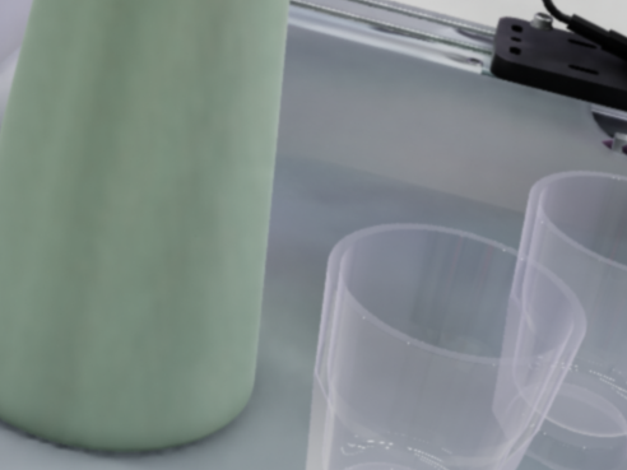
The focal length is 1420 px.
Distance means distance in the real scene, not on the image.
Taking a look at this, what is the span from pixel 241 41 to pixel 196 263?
59mm

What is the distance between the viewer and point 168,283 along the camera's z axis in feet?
1.183

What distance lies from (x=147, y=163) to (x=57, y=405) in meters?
0.071

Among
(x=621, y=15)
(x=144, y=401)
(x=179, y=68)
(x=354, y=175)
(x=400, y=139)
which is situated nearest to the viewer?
(x=179, y=68)

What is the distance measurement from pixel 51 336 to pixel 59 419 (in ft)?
0.077

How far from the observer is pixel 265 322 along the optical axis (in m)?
0.450

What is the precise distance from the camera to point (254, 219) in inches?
14.68

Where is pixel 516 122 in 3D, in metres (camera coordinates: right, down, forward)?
(0.092, -0.051, 0.644)

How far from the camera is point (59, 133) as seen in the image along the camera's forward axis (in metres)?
0.348

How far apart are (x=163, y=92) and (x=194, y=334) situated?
0.068 meters

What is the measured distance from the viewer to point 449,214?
546 millimetres

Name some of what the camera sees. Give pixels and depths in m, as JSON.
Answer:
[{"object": "pale green cup", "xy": [105, 142], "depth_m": 0.344}, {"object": "tumbler", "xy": [465, 316], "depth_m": 0.375}]

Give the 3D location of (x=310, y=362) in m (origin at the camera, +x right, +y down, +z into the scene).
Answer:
(-0.001, 0.039, 0.436)

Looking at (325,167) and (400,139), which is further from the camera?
(400,139)

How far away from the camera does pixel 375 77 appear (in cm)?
65.8

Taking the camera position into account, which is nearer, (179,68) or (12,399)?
(179,68)

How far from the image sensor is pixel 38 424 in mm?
374

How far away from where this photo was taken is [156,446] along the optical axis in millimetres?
380
